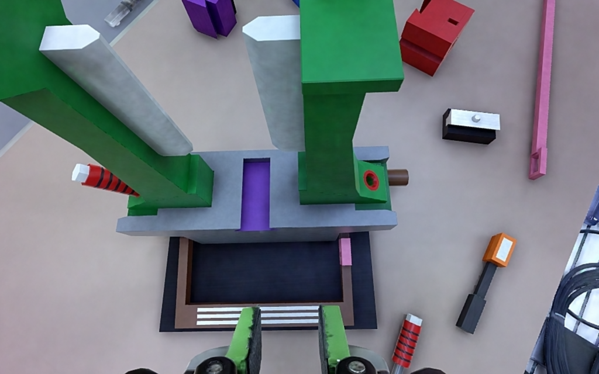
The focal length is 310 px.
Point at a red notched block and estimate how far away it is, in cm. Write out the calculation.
Location: (430, 42)
Edges: (408, 17), (454, 45)
Apparent size = sqrt((454 - 408)^2 + (45 - 17)^2) = 54 px
Actual size ≈ 6.3 cm
Distance from the camera = focal length * actual size / apparent size = 310 * 6.3 / 54 = 36.2 cm
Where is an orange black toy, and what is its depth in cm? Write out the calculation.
Location: (499, 257)
Edges: (465, 331), (506, 234)
Apparent size = sqrt((506 - 465)^2 + (331 - 234)^2) = 105 px
Actual size ≈ 10.3 cm
Distance from the camera = focal length * actual size / apparent size = 310 * 10.3 / 105 = 30.4 cm
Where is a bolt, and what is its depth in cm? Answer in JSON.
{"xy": [408, 326], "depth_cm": 28.2}
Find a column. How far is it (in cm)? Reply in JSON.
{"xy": [333, 61], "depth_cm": 7.3}
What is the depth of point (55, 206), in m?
0.349
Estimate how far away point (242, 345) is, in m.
0.101
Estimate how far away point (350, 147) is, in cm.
14.8
